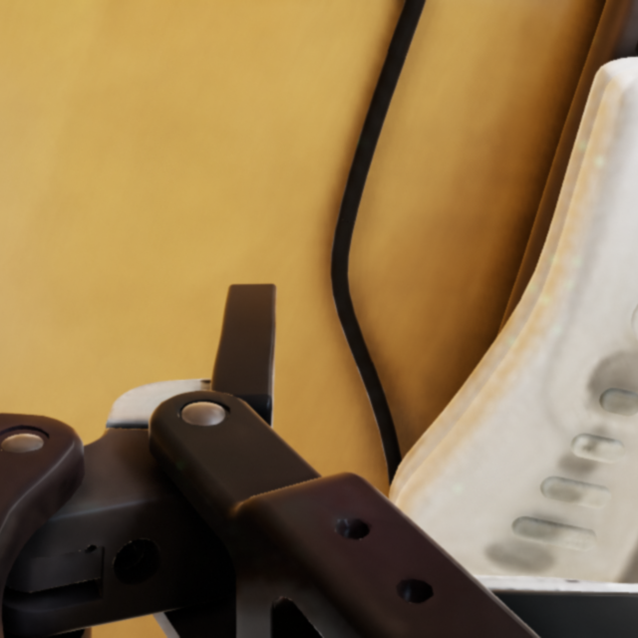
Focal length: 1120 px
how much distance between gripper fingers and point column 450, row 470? 9.7 centimeters
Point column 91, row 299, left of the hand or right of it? left
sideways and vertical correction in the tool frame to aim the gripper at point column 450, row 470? 0.8 centimeters right and 6.8 centimeters down
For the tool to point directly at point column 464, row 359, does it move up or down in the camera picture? down
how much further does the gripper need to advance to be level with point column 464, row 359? 11.6 centimeters
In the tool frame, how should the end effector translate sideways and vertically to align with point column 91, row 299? 8.1 centimeters left and 4.1 centimeters down
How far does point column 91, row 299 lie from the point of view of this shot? 28.7 centimeters
